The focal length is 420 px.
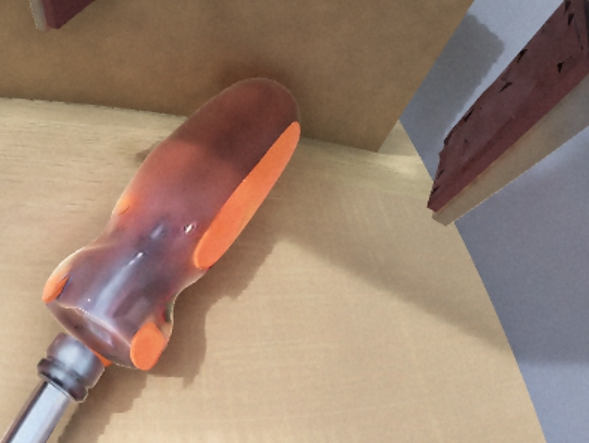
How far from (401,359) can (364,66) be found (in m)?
0.094

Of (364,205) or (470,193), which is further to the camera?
(364,205)

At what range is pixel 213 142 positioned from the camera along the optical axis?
9.2cm

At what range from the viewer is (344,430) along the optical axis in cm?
8.5

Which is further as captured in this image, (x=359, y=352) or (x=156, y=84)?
(x=156, y=84)

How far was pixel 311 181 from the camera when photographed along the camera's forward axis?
13.8cm

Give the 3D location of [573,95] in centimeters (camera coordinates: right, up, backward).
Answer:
(3.5, 1.7, -4.3)

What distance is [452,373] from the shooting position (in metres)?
0.106

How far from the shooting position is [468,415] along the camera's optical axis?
0.098 meters

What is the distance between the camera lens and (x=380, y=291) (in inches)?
4.60

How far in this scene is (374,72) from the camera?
0.445 feet

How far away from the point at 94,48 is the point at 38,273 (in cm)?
6.9

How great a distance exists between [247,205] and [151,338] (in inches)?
1.53

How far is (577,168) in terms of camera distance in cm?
10.9

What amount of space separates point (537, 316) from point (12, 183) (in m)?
0.161

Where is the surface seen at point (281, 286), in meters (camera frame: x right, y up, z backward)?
(-0.003, -0.017, -0.106)

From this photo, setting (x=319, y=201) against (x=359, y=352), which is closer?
(x=359, y=352)
